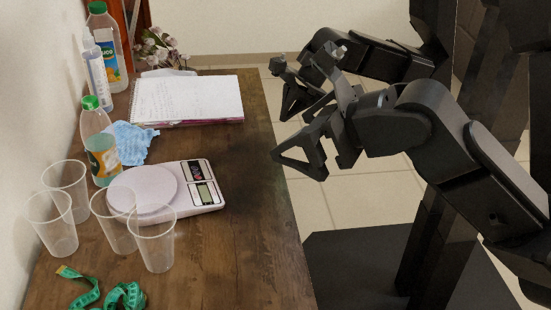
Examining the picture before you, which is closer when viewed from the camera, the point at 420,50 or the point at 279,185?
the point at 279,185

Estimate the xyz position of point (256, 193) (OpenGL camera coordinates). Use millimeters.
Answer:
(-40, -81, -990)

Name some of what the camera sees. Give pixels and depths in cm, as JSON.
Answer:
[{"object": "spray bottle", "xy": [98, 70], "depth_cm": 112.1}, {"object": "white spiral notebook", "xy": [167, 87], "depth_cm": 125.8}, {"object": "green measuring tape", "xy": [138, 303], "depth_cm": 75.6}, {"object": "clear plastic cup", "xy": [150, 221], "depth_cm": 81.7}, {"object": "small clear bottle", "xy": [99, 139], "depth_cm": 90.3}]

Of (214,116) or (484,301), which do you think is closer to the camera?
(214,116)

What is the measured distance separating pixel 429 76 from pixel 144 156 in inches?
26.07

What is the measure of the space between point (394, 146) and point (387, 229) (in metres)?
1.131

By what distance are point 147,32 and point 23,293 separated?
1164mm

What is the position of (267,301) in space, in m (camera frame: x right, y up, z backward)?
(-0.014, -0.245, -0.790)

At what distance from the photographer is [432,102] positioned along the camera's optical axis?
490 millimetres

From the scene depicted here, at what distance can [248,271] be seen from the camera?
83.5 cm

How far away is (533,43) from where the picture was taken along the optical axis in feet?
1.862

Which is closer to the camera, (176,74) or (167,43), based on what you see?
(176,74)

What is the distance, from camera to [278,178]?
102.9 cm

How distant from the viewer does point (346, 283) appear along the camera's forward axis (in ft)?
4.638

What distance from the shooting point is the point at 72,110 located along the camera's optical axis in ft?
3.886

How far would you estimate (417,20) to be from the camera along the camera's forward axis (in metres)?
1.008

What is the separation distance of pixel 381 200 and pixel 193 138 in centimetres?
116.5

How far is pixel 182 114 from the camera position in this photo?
1.163 m
